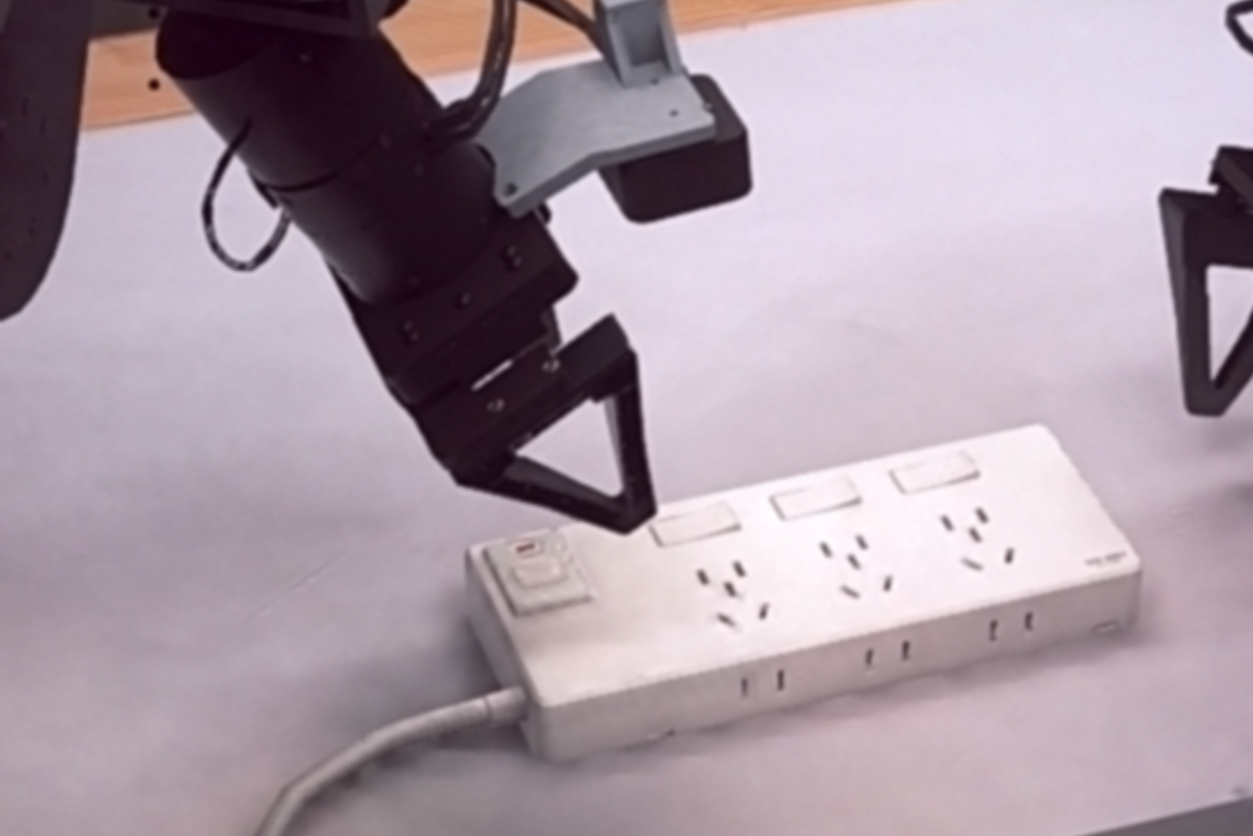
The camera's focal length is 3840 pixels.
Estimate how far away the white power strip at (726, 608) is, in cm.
132.0
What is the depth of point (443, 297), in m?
1.16
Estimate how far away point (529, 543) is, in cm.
129.1
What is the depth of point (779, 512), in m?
1.31
